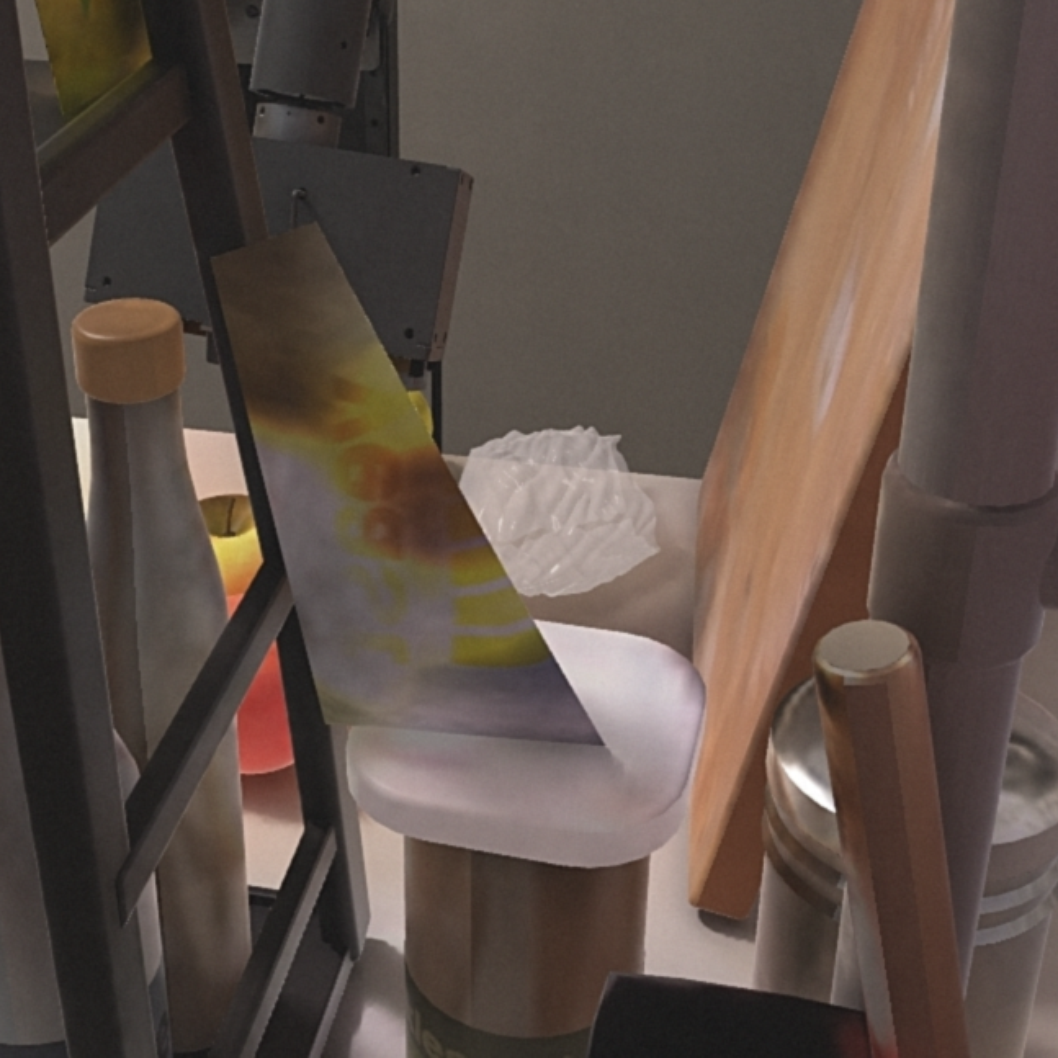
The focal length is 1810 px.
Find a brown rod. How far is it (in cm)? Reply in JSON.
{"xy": [872, 733], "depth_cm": 38.5}
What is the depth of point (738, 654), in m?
0.702
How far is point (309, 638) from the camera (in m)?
0.500
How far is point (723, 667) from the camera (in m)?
0.728
